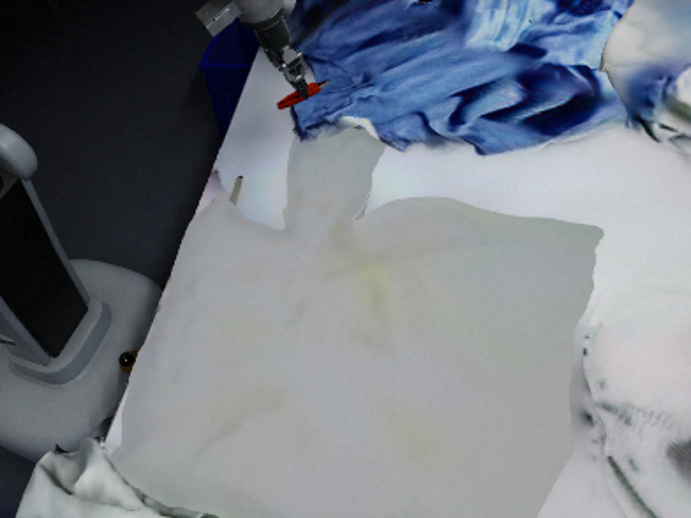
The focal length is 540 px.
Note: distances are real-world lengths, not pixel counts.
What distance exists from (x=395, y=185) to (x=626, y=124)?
42.4 cm

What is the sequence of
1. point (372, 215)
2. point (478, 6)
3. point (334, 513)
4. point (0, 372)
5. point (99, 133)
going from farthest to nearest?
point (99, 133) > point (0, 372) > point (478, 6) > point (372, 215) > point (334, 513)

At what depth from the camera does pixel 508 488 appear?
66.8 cm

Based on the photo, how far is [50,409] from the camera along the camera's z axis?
133.4 centimetres

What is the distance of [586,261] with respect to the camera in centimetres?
84.7

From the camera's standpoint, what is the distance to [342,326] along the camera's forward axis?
749mm

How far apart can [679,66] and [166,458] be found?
0.98m

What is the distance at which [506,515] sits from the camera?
0.65m

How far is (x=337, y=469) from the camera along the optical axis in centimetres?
65.6

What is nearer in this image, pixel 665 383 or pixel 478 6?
pixel 665 383

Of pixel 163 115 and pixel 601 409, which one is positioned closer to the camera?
pixel 601 409

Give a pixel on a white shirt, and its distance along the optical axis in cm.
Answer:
(369, 425), 68.1 cm

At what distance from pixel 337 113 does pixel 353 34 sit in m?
0.24

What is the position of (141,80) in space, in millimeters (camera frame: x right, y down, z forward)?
(-1028, -901, 2556)

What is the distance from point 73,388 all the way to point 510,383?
1.12 metres

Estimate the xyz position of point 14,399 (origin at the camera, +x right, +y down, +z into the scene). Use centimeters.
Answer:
(-85.5, 36.0, 134.8)

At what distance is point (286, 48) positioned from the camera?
0.82m

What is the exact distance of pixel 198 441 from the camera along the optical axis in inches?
26.64
